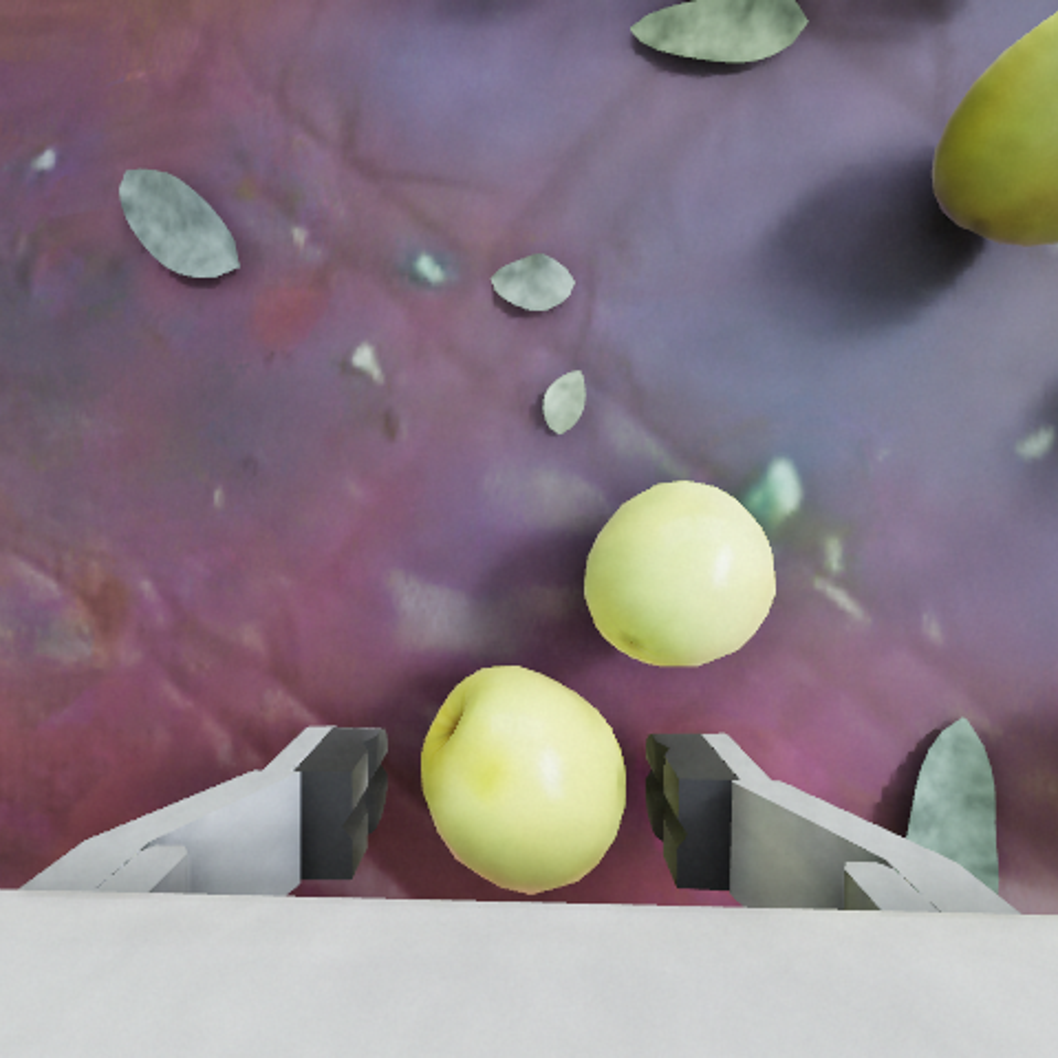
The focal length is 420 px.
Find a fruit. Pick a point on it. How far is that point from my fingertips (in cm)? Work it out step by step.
Where the fingertips would meet: pixel (515, 762), depth ≈ 8.6 cm
Fruit: pixel (512, 772), depth ≈ 6.5 cm
Ahead = object depth - fingertip depth = 6.5 - 8.6 = -2.1 cm
Right of the fingertips ≈ 0.0 cm
Down from the fingertips ≈ -1.0 cm
Distance = √(ahead² + right² + down²) = √((-2.1)² + 0.0² + (-1.0)²) = 2.3 cm
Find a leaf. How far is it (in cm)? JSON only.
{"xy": [164, 214], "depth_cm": 10.3}
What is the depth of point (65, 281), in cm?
10.6
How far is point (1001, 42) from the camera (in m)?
0.090
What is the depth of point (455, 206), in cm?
10.1
